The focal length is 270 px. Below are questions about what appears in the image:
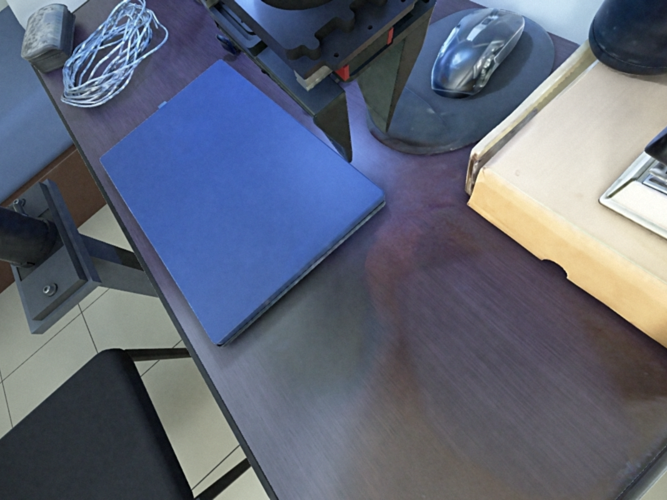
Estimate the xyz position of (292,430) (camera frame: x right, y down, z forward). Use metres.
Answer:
(-0.038, 0.164, 0.249)

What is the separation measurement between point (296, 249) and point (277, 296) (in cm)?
5.2

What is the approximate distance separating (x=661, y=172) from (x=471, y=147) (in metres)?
0.15

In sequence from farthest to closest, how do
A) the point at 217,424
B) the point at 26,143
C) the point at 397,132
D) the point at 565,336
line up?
the point at 26,143
the point at 217,424
the point at 397,132
the point at 565,336

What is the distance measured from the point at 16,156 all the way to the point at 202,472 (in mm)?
1424

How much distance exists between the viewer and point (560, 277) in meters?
0.24

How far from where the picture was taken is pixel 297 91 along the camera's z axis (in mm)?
143

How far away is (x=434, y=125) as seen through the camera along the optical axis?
304mm

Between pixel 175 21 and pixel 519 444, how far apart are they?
0.77m

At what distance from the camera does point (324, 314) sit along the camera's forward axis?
0.907 ft

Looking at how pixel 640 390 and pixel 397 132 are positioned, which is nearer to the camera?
pixel 640 390

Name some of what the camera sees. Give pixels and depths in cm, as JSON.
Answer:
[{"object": "computer mouse", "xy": [474, 61], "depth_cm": 29.8}, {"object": "blue closed laptop", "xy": [292, 205], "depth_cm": 30.0}]

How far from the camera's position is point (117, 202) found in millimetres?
385

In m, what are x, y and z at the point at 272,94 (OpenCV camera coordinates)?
(-0.087, -0.222, 0.390)

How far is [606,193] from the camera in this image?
20.7 centimetres

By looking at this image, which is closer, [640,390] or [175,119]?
[640,390]

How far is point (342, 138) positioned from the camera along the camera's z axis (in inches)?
6.91

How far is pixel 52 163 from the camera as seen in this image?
47.38 inches
